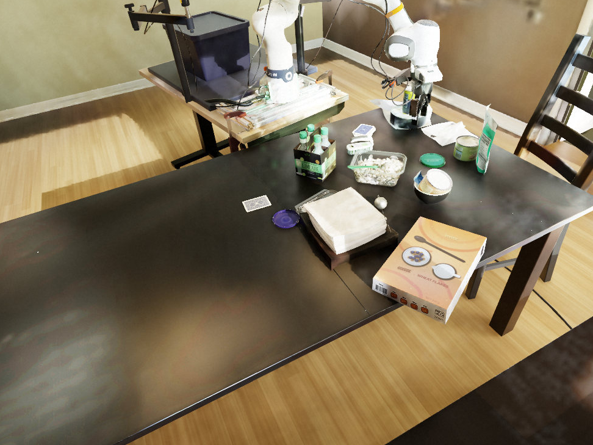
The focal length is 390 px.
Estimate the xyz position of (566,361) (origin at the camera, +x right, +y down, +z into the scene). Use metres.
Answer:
(0.779, 0.402, 1.135)

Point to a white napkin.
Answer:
(446,130)

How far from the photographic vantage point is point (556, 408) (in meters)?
1.04

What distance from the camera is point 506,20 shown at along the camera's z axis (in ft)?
9.28

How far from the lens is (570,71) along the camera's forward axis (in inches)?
63.70

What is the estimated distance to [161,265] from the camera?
1.15 meters

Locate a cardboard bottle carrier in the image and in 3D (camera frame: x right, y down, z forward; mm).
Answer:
(315, 163), at (65, -207, 1375)

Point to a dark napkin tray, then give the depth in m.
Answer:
(316, 237), 1.141 m

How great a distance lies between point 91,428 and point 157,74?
1.93 metres

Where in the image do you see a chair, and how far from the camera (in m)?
(535, 121), 1.758 m

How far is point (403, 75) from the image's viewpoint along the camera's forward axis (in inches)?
55.58

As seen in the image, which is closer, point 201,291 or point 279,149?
point 201,291

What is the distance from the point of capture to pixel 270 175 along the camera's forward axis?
57.83 inches

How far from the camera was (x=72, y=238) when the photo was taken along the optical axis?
1270 millimetres

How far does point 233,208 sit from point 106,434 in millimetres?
743

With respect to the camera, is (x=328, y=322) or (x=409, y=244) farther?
(x=409, y=244)

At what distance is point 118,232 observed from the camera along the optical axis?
1.28 metres

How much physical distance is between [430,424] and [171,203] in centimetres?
105.6

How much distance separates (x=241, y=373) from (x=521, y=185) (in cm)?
108.6

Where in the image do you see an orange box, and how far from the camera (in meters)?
(427, 275), 0.983 meters

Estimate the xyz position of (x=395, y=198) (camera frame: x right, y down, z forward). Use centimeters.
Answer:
(33.3, -8.2, 131.2)

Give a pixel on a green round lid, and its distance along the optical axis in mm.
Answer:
(436, 160), 1453 mm

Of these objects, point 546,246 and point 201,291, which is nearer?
point 201,291
